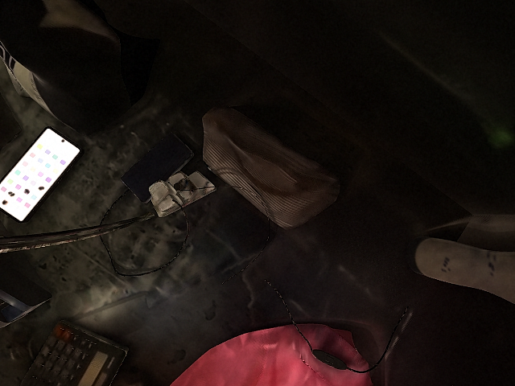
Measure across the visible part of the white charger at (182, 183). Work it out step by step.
Real span ≈ 5.6 cm
Edge pixels: (173, 174), (195, 196)
Span in pixels = sqrt((195 - 173)^2 + (196 - 174)^2) = 31 px
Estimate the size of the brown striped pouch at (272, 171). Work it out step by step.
Real span ≈ 26.7 cm
Edge pixels: (205, 115), (320, 212)
Span in pixels = sqrt((320 - 205)^2 + (212 - 115)^2) = 150 px
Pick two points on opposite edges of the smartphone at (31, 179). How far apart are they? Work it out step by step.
Real span ≈ 17.3 cm
Edge pixels: (4, 213), (67, 136)
Span in pixels = sqrt((67 - 4)^2 + (213 - 136)^2) = 99 px
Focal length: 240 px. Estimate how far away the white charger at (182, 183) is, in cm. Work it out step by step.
Depth = focal length * real span / span in pixels = 240 * 5.6 / 31 = 43.4 cm
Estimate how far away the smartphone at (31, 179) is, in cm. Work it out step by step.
Depth = focal length * real span / span in pixels = 240 * 17.3 / 99 = 41.9 cm
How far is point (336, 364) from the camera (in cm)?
40.4
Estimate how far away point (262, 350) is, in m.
0.44
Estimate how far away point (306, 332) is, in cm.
45.7
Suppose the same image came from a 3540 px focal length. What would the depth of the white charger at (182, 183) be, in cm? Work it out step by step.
Depth = focal length * real span / span in pixels = 3540 * 5.6 / 31 = 639.5 cm
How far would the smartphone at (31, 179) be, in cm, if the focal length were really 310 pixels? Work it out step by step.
Depth = focal length * real span / span in pixels = 310 * 17.3 / 99 = 54.2 cm
